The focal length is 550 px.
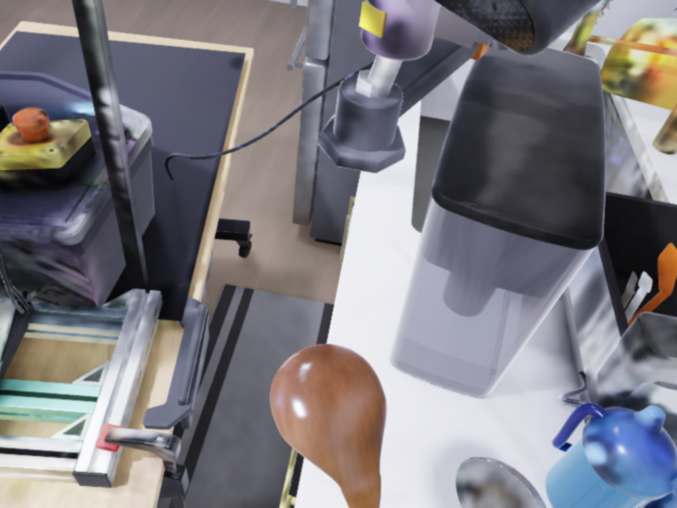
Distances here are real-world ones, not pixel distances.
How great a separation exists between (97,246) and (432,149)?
885mm

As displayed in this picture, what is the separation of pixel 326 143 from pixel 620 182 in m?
0.982

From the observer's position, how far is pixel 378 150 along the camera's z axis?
11.52 inches

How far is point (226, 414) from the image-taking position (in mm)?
1526

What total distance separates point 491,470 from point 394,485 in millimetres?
213

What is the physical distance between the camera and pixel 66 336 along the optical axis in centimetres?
80.5

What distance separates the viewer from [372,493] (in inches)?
13.35

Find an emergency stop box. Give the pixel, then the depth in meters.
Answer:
(56,149), 0.706 meters

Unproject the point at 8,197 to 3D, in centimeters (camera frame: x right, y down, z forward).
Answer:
(-43.7, -7.5, 71.4)

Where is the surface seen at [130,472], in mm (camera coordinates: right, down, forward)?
(-268, 282, 701)

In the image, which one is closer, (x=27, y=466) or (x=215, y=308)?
(x=27, y=466)

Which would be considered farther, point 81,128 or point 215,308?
point 215,308

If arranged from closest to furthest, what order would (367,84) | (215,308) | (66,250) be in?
(367,84) < (66,250) < (215,308)

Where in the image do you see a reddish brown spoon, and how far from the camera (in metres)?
(345, 425), 0.337 metres

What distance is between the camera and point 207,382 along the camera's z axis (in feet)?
5.205

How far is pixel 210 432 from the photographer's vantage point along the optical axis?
1483 mm

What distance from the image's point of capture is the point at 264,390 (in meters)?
1.591

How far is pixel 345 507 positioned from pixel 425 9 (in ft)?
1.440

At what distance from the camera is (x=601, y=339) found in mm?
556

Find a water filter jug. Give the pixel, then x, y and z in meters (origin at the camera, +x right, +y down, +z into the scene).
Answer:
[501, 273], at (0.137, 0.017, 0.467)
